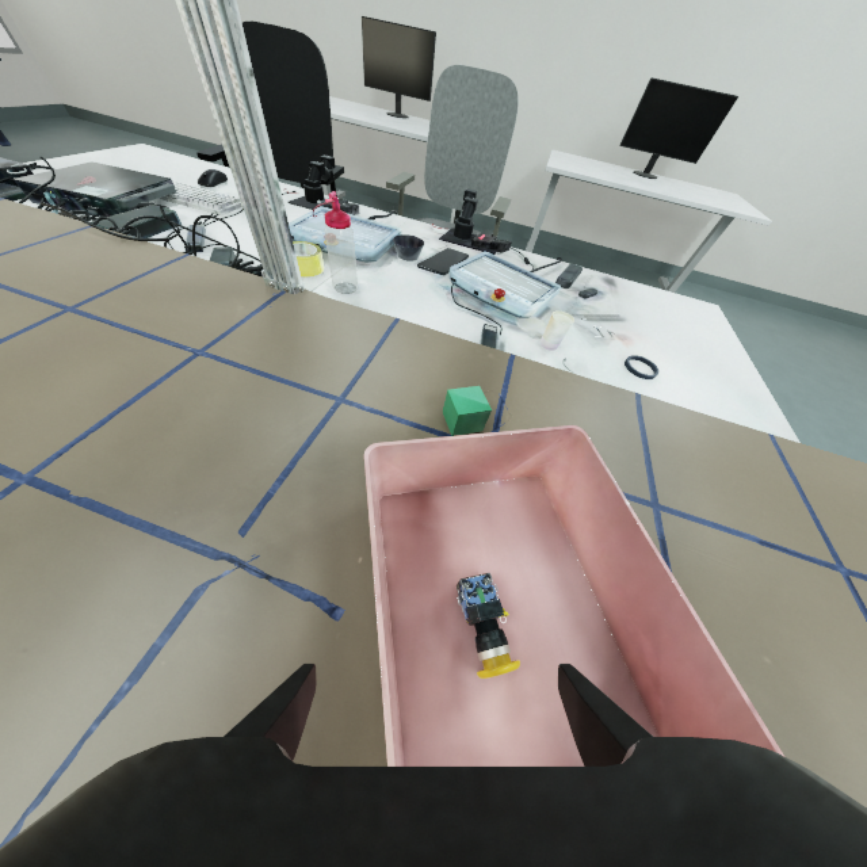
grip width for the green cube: 72 millimeters
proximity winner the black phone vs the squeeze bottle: the squeeze bottle
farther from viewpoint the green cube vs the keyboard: the keyboard
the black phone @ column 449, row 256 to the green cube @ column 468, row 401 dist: 766 millimeters
